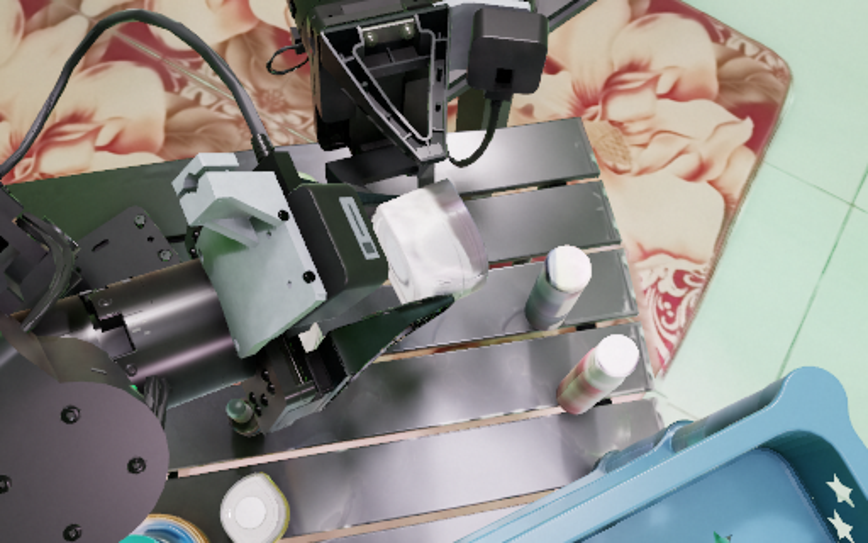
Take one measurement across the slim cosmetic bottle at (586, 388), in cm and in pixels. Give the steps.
Real span ≈ 2.8 cm
Endpoints: (571, 371), (598, 401)
Apparent span = √((598 − 571)² + (401 − 371)²) = 40 px
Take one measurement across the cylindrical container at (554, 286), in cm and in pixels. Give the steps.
Real span ≈ 3.2 cm
Endpoints: (536, 278), (577, 298)
Apparent span = √((577 − 536)² + (298 − 278)²) = 46 px
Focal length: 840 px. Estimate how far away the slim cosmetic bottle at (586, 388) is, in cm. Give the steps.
Depth = focal length × real span / apparent span = 840 × 2.8 / 40 = 58.8 cm
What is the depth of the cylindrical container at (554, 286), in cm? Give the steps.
Depth = focal length × real span / apparent span = 840 × 3.2 / 46 = 58.4 cm
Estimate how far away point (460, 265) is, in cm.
39.3
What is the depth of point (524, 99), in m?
1.315
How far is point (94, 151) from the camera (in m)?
1.273
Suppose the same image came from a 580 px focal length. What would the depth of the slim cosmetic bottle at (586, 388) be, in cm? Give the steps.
Depth = focal length × real span / apparent span = 580 × 2.8 / 40 = 40.6 cm
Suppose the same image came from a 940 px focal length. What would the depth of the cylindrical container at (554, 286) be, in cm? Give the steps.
Depth = focal length × real span / apparent span = 940 × 3.2 / 46 = 65.4 cm
